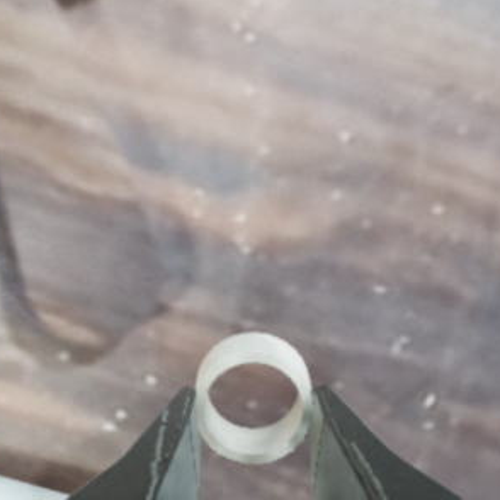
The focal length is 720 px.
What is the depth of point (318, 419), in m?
0.116
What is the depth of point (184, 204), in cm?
16.5
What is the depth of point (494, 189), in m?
0.164
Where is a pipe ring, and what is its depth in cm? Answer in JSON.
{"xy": [225, 432], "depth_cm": 13.1}
